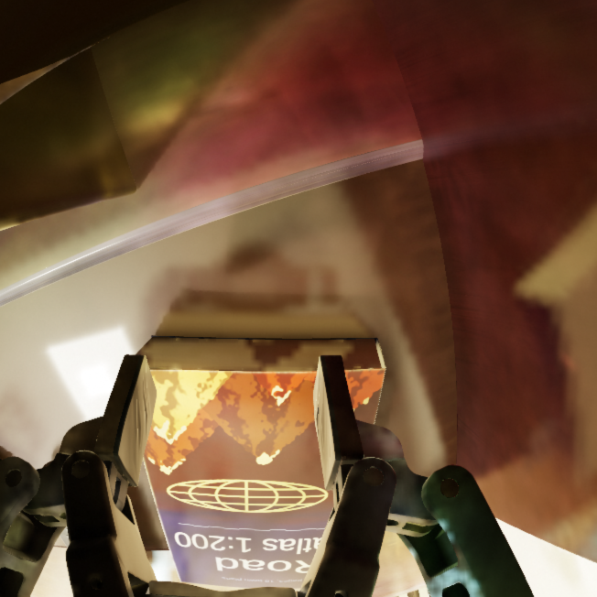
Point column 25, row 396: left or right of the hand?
left

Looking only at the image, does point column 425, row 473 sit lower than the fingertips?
yes

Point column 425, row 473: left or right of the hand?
right

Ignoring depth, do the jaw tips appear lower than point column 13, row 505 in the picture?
no

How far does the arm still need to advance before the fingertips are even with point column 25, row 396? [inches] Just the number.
1.0

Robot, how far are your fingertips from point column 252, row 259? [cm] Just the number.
5.0

